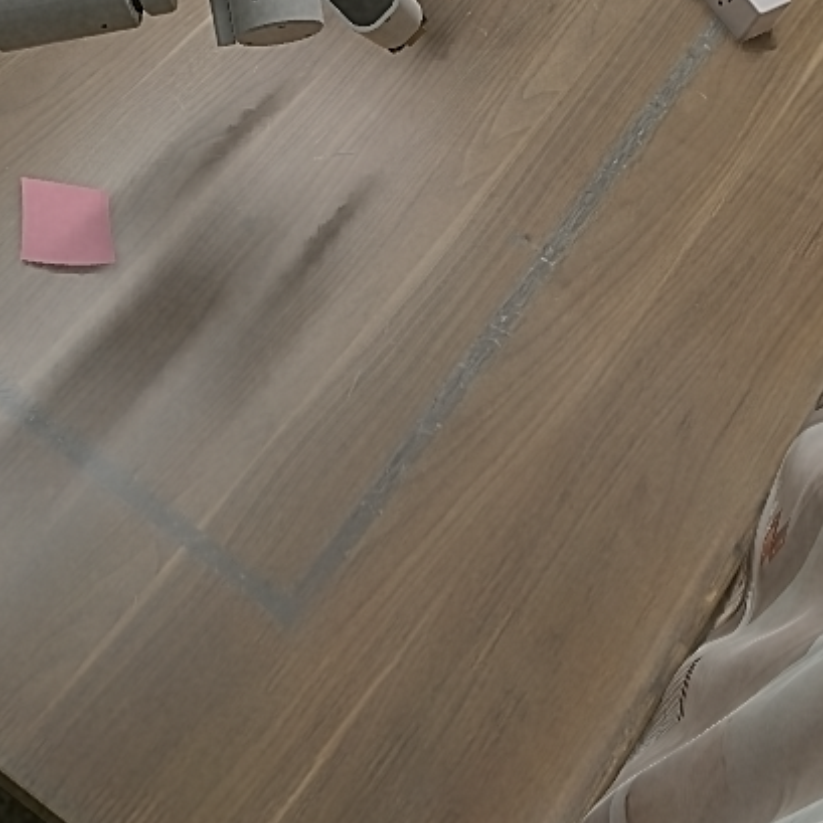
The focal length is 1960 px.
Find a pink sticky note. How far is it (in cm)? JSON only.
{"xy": [55, 210], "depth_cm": 156.5}
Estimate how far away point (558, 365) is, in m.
1.64
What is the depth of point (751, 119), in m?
1.86
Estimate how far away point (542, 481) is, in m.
1.58
